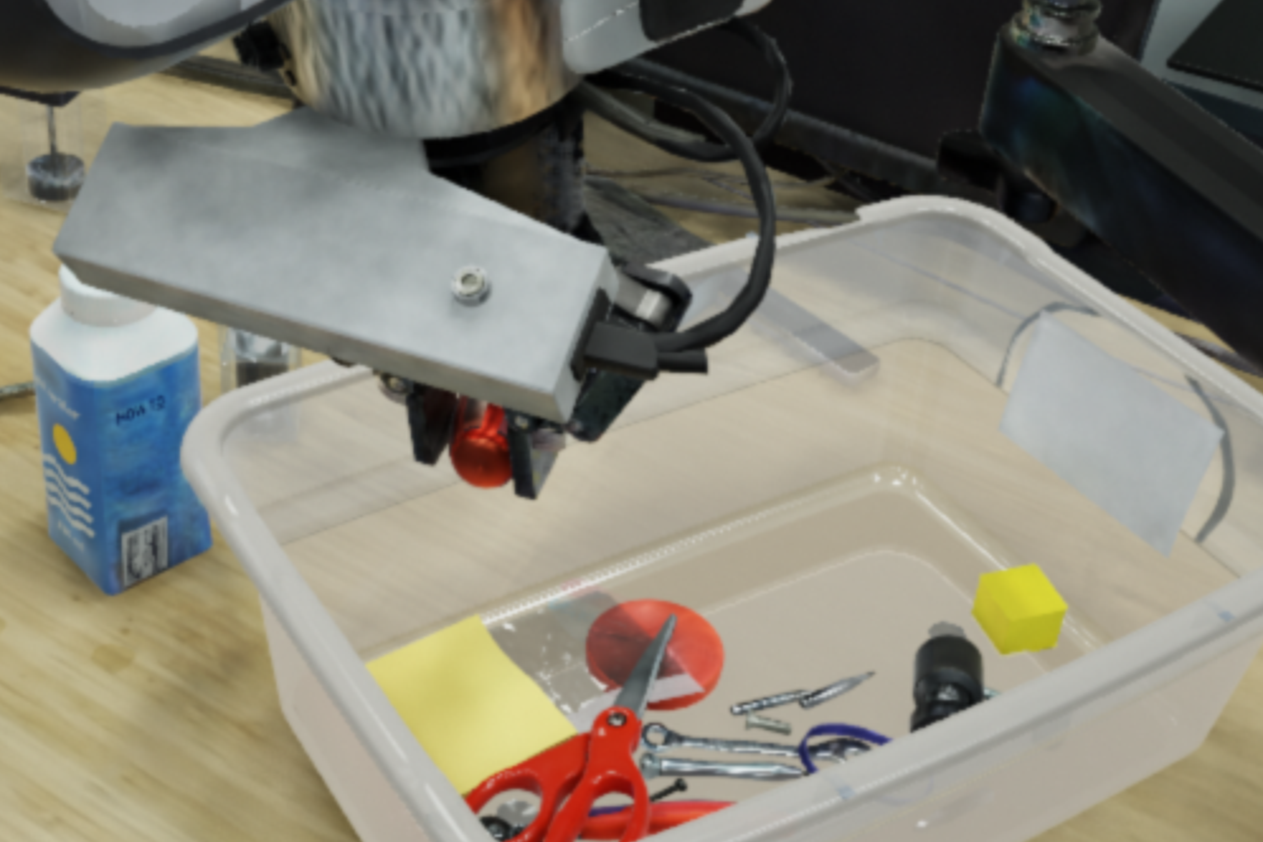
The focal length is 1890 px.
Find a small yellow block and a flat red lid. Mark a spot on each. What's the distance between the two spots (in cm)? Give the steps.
Small yellow block: at (1003, 607), depth ≈ 81.4 cm
Flat red lid: at (683, 647), depth ≈ 80.2 cm
Offset across the image ≈ 13.9 cm
Depth offset = 81.4 - 80.2 = 1.2 cm
Straight-line distance = sqrt(offset across the image^2 + depth offset^2) = sqrt(13.9^2 + 1.2^2) = 14.0 cm
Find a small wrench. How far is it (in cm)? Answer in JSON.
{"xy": [721, 744], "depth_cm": 76.7}
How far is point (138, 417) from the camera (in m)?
0.782
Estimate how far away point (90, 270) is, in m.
0.463
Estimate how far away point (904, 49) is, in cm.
99.7
